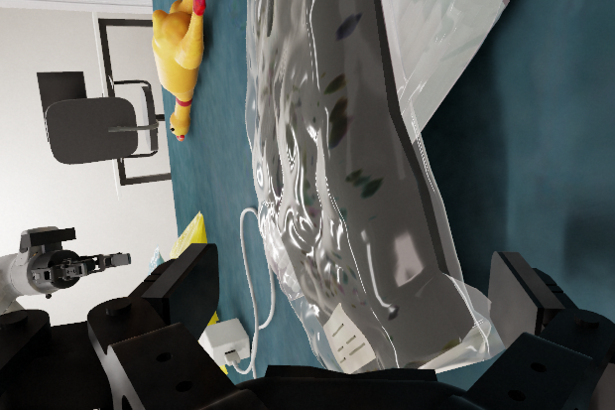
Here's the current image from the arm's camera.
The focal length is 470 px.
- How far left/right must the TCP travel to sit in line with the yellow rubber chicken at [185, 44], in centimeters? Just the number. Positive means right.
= -19.1
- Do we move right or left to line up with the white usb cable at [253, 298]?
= left
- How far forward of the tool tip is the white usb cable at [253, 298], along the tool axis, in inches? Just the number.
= 12.1
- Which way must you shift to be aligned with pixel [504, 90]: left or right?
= right
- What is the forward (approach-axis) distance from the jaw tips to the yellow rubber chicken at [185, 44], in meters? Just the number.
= 0.390
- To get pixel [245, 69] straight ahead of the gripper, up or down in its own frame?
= up
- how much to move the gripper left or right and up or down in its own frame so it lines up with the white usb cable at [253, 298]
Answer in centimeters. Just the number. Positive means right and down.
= -11.1, 17.6
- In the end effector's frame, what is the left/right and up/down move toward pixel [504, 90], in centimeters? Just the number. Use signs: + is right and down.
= 5.1, -5.6
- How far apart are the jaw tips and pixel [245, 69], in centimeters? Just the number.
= 31.5
